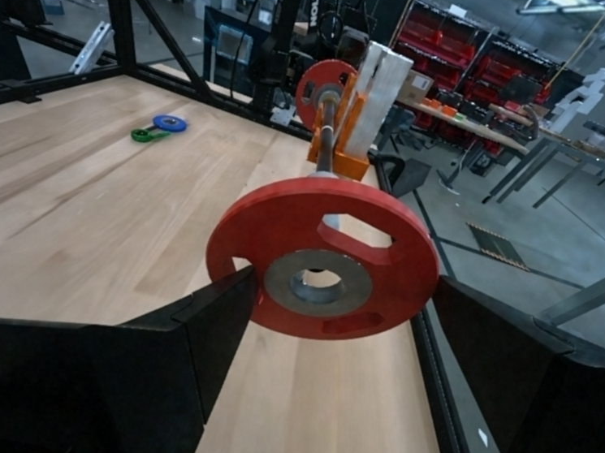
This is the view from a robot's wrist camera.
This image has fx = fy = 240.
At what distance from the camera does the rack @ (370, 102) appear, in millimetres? 180 millimetres.
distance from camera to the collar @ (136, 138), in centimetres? 45.4 centimetres.
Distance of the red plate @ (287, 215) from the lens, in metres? 0.081 metres.
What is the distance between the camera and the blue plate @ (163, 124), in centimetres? 51.5 centimetres.
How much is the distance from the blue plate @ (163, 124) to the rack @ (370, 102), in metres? 0.492 metres.
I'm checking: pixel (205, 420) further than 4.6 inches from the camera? No.
